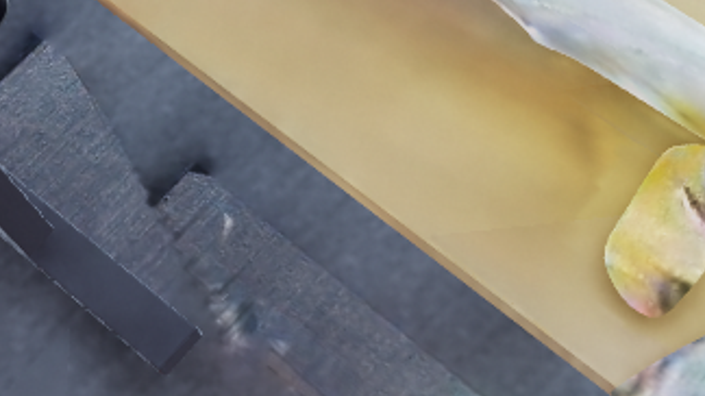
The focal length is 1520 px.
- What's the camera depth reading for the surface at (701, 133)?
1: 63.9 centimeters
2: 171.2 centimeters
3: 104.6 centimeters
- 3
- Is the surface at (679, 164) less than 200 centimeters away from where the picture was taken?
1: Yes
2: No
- 1
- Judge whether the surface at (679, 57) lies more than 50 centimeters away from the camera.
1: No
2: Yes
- 2
